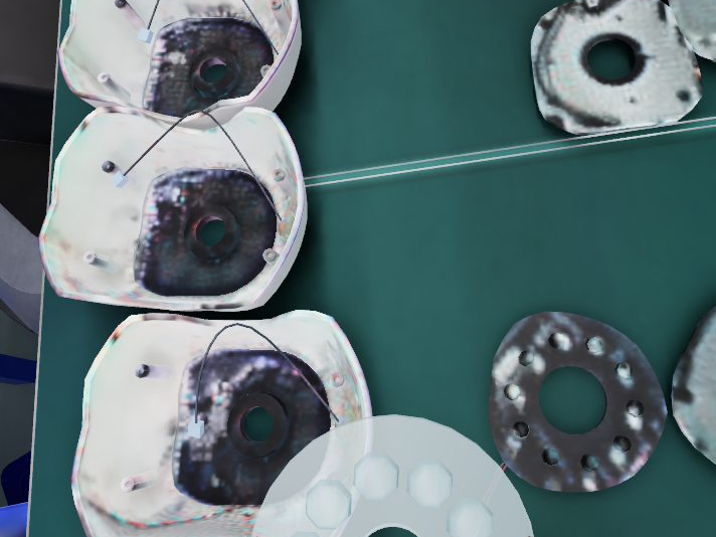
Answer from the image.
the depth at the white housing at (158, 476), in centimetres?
About 19.4 centimetres from the camera.
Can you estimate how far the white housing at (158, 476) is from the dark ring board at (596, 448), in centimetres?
I'd say 14.1 centimetres.
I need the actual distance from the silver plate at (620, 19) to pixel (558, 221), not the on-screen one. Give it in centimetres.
My estimate is 8.2 centimetres.
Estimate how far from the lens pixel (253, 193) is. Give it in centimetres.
The camera is 22.2 centimetres from pixel (253, 193).
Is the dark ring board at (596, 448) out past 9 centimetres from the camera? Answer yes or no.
yes
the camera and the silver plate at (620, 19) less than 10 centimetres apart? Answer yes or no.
no
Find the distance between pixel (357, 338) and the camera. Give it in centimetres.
Its depth is about 20.7 centimetres.
